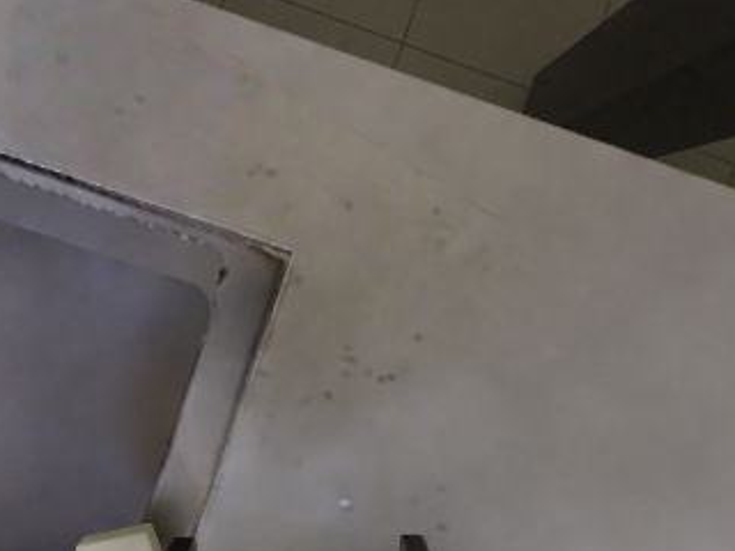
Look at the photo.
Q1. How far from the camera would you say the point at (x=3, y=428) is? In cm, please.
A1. The point at (x=3, y=428) sits about 40.9 cm away.

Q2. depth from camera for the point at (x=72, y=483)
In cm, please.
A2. About 41.6 cm.

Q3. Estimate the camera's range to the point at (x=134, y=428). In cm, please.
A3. Depth: 41.9 cm.

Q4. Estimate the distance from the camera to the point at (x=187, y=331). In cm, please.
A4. I'd estimate 41.9 cm.

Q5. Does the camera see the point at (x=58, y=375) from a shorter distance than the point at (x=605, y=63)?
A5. Yes.

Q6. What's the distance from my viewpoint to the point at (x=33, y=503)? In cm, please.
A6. Maybe 41.4 cm.

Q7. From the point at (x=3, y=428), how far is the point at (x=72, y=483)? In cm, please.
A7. Somewhere around 6.6 cm.

